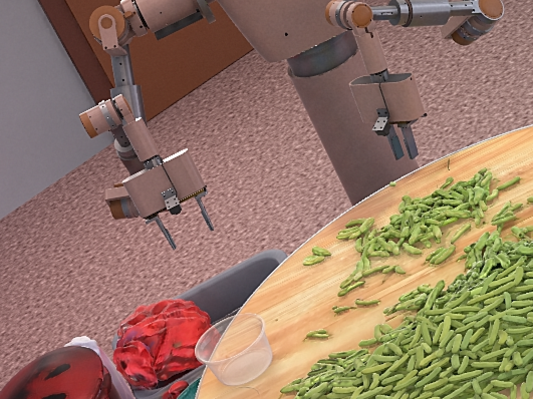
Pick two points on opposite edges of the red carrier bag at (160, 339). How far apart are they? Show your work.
Actual size ≈ 24.0 cm
Opposite edges: (113, 362), (209, 317)
Size in the image = √((209 - 113)² + (362 - 317)²) = 106 px
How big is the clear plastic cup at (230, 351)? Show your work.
Actual size ≈ 12.4 cm
Opposite edges: (200, 362), (267, 340)
Size in the image = √((267 - 200)² + (362 - 340)²) = 71 px
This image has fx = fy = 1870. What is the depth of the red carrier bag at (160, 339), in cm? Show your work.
Distance = focal length × actual size / size in the image = 1870 × 24.0 / 106 = 423.4 cm
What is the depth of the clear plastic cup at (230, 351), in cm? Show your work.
Distance = focal length × actual size / size in the image = 1870 × 12.4 / 71 = 326.6 cm
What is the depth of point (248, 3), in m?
3.887
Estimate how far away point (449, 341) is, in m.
3.075
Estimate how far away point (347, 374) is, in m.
3.145
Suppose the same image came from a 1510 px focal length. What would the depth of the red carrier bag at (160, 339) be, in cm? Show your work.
Distance = focal length × actual size / size in the image = 1510 × 24.0 / 106 = 341.9 cm
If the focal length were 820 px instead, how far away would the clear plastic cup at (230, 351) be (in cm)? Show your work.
Distance = focal length × actual size / size in the image = 820 × 12.4 / 71 = 143.2 cm
